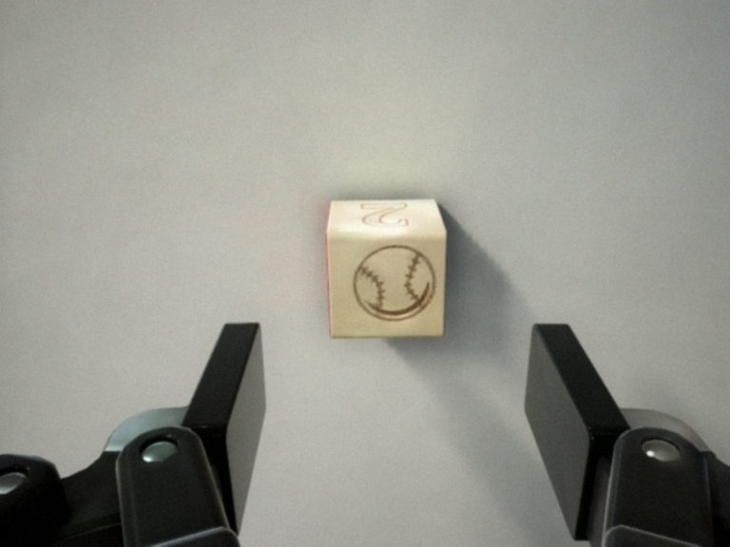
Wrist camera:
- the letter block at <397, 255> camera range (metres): 0.169
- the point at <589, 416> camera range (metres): 0.105
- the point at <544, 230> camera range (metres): 0.200
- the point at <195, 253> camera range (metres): 0.202
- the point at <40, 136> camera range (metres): 0.188
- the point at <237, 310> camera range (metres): 0.209
